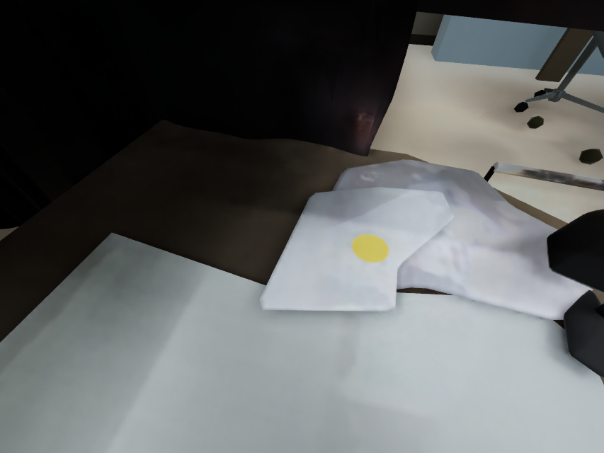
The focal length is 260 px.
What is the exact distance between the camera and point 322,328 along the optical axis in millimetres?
134

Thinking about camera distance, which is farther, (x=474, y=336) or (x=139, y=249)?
(x=139, y=249)

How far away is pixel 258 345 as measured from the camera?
4.98 inches

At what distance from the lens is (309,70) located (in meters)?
0.222

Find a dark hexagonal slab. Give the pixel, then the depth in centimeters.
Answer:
[595,335], 12.7 centimeters

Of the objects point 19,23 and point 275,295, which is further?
point 19,23

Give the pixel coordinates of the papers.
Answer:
(331,233)

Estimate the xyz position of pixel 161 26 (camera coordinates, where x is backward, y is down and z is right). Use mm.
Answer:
(-216, -172, -122)

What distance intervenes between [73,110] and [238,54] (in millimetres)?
159

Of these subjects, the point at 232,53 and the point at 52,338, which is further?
the point at 232,53

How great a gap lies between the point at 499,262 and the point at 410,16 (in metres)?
0.179

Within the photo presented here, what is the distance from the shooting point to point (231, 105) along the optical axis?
0.251 m

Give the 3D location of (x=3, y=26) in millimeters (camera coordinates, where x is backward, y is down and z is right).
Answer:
(-171, -139, -208)

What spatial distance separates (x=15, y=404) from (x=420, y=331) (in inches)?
7.39

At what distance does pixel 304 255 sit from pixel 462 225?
0.114 m

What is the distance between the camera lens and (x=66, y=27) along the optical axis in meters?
0.249

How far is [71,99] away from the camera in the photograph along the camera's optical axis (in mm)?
222

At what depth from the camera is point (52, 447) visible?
9.7cm

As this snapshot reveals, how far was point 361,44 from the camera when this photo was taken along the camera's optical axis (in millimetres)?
203
